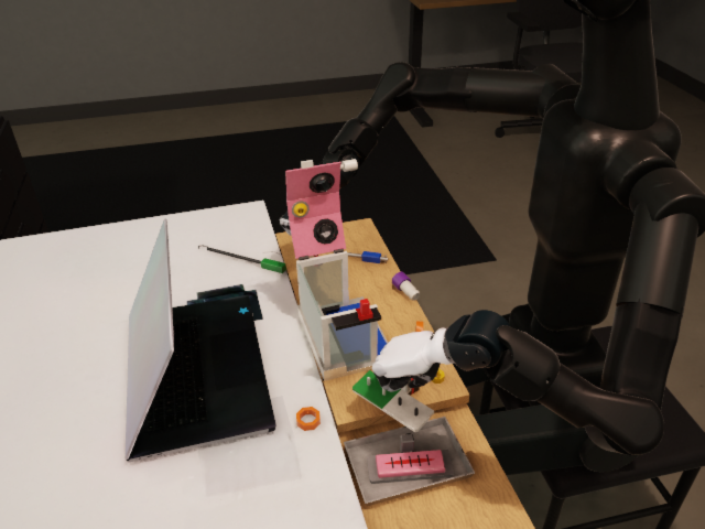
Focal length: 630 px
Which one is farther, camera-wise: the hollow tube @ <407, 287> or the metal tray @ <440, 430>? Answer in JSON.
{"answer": "hollow tube"}
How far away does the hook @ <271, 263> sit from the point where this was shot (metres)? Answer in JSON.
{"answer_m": 1.45}
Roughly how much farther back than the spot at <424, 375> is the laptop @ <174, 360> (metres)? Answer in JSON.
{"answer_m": 0.18}
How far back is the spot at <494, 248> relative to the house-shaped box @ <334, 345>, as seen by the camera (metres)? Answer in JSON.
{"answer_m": 1.65}
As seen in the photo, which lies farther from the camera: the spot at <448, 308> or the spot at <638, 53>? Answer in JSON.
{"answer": "spot at <448, 308>"}
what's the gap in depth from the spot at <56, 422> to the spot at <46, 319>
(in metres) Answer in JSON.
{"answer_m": 0.22}
